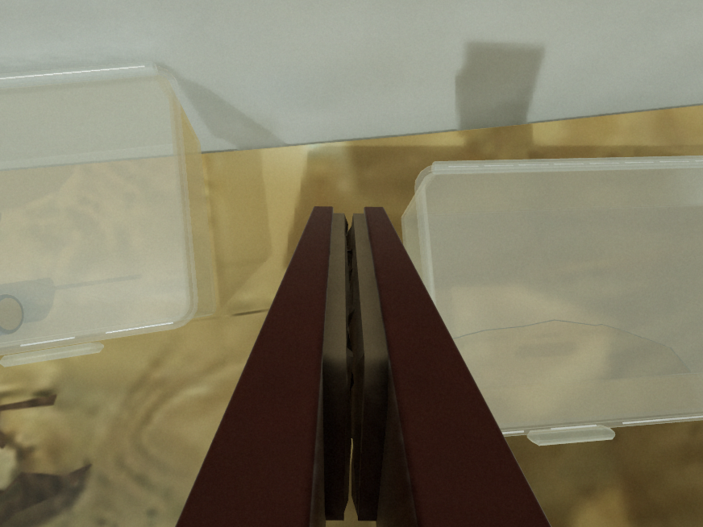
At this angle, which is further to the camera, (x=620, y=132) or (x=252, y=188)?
(x=620, y=132)

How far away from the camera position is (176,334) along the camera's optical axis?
0.137 m

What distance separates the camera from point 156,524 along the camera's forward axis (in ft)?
0.418

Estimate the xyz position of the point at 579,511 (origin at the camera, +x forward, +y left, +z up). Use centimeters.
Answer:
(14.0, -8.3, -9.1)

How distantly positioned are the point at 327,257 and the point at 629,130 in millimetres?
189

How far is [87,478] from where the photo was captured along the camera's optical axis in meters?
0.128

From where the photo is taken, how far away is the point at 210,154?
150mm

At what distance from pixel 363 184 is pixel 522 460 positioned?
0.122 metres

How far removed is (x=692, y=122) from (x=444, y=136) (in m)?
0.118

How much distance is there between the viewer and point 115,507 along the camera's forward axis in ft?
0.417

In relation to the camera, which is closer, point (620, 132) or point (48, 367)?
point (48, 367)

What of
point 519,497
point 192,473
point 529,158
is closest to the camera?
point 519,497

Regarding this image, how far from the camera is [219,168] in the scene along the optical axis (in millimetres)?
149

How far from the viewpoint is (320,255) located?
0.047 metres

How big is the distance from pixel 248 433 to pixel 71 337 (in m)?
0.098

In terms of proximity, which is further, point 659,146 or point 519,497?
point 659,146

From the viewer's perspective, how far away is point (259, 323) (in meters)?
0.141

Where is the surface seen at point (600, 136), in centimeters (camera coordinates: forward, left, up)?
(16.9, -11.2, 5.7)

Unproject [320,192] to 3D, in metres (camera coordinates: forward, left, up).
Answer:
(0.152, 0.013, 0.029)

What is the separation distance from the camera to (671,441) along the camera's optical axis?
0.487 feet

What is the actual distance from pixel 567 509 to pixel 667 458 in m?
0.045

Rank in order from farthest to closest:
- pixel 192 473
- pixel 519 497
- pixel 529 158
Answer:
pixel 529 158 > pixel 192 473 > pixel 519 497
